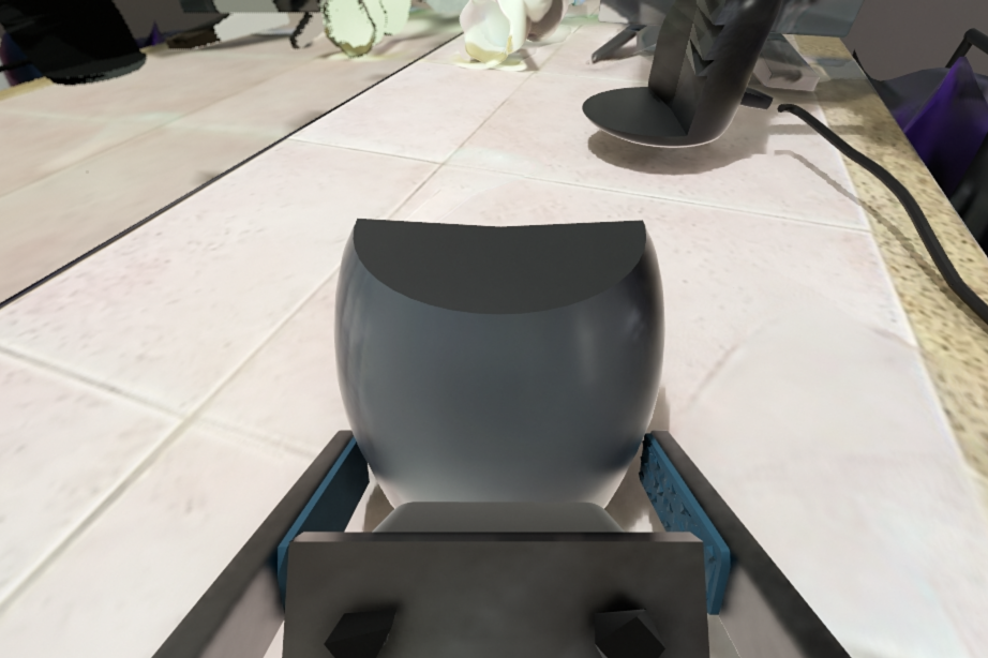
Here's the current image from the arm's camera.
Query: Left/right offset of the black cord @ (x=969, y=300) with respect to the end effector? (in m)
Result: right 0.244 m
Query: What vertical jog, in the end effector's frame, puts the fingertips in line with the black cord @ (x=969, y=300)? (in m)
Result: up 0.035 m
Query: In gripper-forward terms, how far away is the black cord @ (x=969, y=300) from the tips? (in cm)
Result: ~9.3 cm
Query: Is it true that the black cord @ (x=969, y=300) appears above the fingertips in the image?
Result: yes
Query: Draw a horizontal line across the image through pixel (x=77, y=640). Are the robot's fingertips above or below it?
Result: above
